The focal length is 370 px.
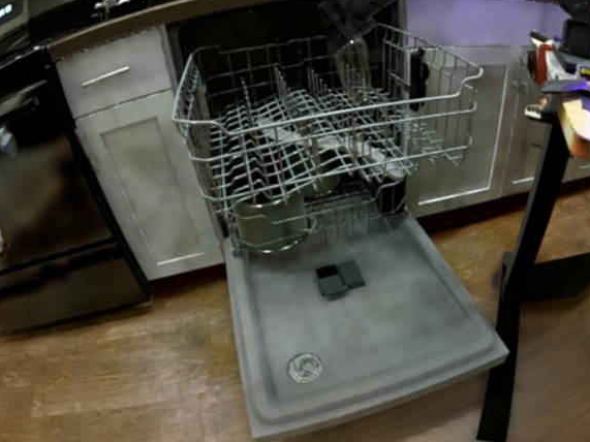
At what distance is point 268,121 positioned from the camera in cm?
96.1

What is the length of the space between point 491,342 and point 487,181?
744 mm

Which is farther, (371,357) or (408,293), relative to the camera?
(408,293)

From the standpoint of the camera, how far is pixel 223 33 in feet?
4.26

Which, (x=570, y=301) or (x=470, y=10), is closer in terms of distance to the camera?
(x=470, y=10)

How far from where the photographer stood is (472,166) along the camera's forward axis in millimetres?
1211

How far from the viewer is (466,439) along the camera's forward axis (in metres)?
0.74

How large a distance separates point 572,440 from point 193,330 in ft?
3.84

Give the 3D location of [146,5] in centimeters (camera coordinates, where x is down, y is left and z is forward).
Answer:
(-71.5, 51.8, 105.2)

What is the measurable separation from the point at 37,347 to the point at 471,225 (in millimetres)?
1781

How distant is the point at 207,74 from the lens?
1.38 meters

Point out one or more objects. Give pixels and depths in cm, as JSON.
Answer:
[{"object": "drawer", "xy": [86, 83], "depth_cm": 78.6}, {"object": "dishwasher rack", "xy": [416, 62], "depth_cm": 73.5}]

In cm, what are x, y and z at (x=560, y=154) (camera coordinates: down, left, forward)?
(-16.1, -59.9, 69.3)

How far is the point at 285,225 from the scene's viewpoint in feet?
3.25

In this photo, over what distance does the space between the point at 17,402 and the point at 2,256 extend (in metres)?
0.52

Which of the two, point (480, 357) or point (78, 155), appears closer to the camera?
point (480, 357)

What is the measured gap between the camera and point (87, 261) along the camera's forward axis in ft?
3.48

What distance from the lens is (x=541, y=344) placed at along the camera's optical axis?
0.90 m
